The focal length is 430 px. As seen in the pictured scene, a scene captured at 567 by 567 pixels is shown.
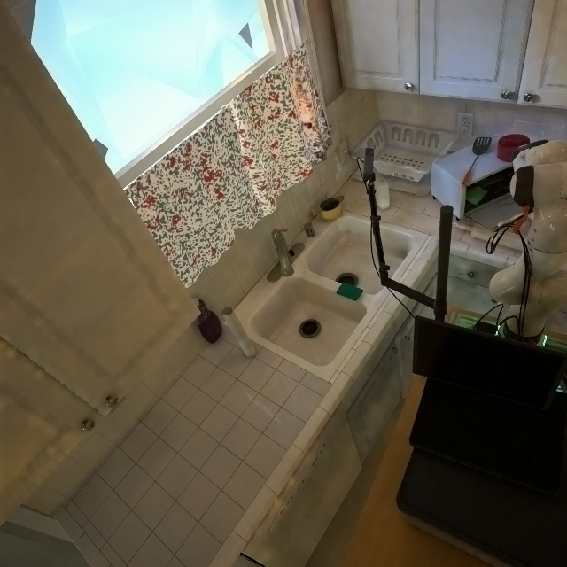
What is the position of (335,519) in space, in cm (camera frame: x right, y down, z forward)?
(25.4, 115.5, 210.1)

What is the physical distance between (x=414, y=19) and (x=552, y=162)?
828mm

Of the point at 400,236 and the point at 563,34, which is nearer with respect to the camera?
the point at 563,34

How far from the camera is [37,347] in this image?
91.7 cm

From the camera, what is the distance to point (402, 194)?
84.15 inches

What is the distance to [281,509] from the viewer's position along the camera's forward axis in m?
1.46

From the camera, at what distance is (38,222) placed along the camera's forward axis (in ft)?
2.73

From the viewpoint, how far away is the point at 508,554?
1045mm

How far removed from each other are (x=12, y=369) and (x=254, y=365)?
36.62 inches

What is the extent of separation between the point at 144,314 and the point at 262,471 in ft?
2.25

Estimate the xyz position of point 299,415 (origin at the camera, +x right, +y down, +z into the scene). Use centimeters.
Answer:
(5.8, 46.5, 151.7)

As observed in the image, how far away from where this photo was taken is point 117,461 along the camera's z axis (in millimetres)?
1570

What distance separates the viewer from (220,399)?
1.64 meters

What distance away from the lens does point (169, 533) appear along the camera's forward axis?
4.475 feet

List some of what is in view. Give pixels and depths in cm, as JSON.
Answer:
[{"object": "white dish rack", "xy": [404, 172], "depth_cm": 213.0}, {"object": "cabinet door", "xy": [369, 405], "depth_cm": 190.6}, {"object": "dishwasher door", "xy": [289, 543], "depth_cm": 164.7}, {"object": "laptop", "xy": [504, 382], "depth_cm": 118.7}]

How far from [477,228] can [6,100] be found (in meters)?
1.68

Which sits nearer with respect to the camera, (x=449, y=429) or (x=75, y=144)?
(x=75, y=144)

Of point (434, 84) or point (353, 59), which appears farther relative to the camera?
point (353, 59)
